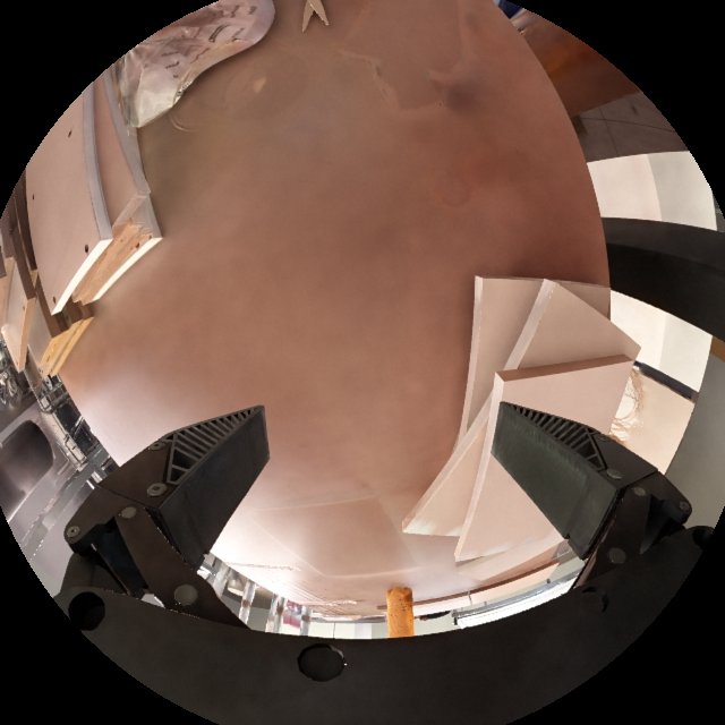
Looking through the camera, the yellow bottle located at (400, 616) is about 0.423 m away.
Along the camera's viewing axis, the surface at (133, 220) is 0.144 m out.
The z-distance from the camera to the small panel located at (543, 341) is 0.165 m.
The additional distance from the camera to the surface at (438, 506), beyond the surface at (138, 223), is 0.094 m.
